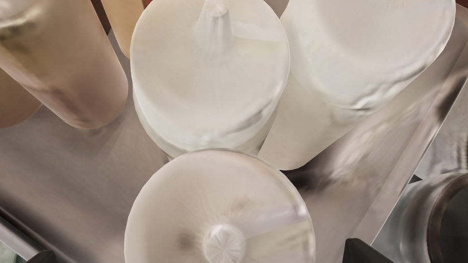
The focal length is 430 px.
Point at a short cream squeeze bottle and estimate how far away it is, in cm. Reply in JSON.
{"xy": [226, 87], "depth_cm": 11.4}
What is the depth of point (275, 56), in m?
0.120
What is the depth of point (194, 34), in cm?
11.2
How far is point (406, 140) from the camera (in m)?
0.148
